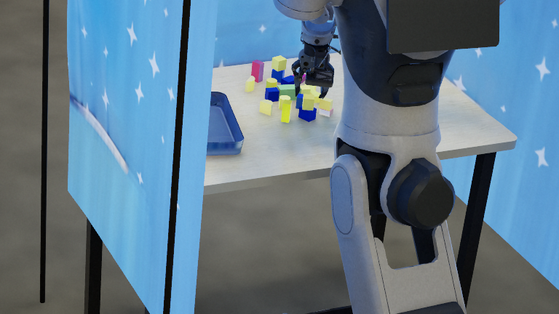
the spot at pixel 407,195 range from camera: 3.02 metres
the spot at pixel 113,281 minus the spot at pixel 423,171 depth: 1.10 metres
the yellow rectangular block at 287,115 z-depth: 3.52 metres
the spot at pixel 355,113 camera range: 3.09 metres
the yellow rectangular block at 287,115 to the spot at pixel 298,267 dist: 0.89 metres
